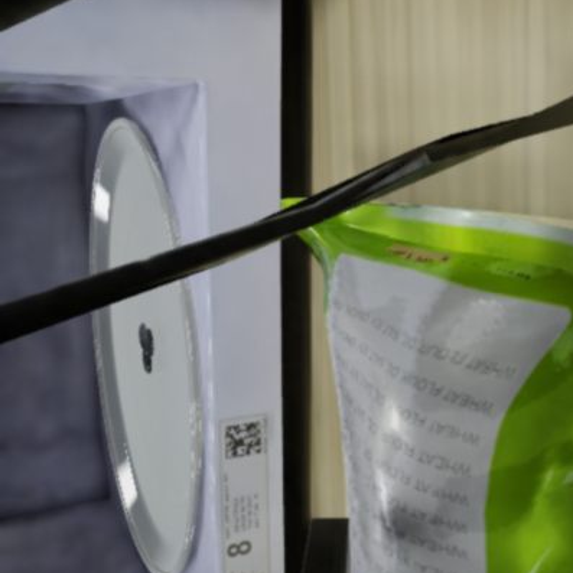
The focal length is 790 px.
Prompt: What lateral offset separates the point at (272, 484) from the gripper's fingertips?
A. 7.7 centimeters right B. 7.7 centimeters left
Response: B. 7.7 centimeters left

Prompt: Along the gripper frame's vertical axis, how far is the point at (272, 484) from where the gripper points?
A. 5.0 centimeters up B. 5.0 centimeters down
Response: B. 5.0 centimeters down

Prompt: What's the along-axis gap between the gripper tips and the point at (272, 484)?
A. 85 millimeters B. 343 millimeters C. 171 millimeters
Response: C. 171 millimeters

